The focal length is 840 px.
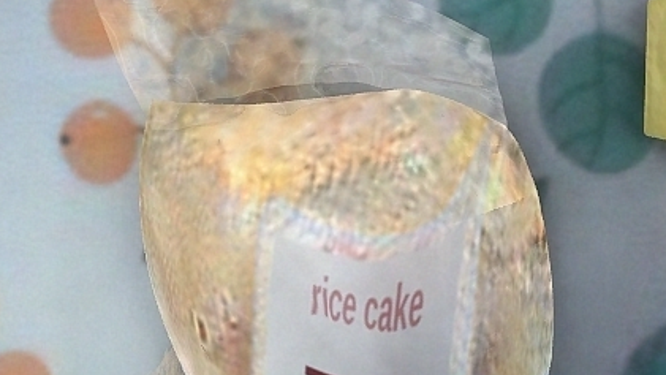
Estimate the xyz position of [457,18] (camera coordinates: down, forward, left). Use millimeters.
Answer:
(-42, 207, -31)

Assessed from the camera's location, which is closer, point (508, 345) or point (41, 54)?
point (508, 345)

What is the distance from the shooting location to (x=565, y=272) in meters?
0.21

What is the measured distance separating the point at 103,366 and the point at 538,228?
0.12 meters

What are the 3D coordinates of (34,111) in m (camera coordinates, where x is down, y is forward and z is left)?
(-0.019, 0.210, 0.074)

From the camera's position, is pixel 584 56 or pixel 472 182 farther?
pixel 584 56

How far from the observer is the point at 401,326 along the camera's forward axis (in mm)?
163

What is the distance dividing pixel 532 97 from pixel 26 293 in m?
0.14

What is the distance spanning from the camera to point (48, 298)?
0.712ft

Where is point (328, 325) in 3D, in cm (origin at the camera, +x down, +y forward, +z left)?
(2.7, 16.4, 0.1)

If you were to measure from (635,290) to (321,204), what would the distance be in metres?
0.10

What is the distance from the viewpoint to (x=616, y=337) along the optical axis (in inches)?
8.54

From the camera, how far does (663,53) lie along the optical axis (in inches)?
7.65

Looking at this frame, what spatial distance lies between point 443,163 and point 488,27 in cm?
5.1

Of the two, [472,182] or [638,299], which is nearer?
[472,182]

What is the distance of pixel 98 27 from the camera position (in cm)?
20.8

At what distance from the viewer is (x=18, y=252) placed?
21.5 centimetres

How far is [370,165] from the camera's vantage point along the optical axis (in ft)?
0.56

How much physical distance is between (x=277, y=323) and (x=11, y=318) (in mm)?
88

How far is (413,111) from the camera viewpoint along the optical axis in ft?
0.58
